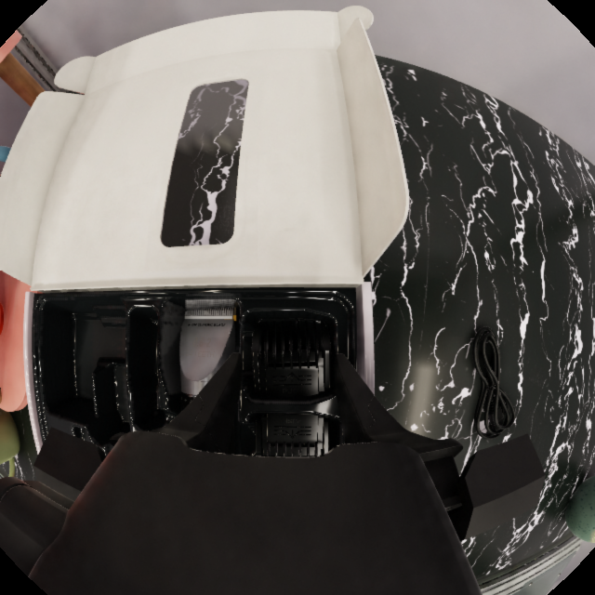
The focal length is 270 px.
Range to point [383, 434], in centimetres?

8.5 centimetres

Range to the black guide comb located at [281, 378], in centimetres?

15.5 centimetres

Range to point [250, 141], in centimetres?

15.3 centimetres

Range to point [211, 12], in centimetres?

20.1 centimetres

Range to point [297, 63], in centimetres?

16.1 centimetres

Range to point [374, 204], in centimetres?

12.6 centimetres

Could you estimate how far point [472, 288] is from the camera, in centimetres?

21.0 centimetres

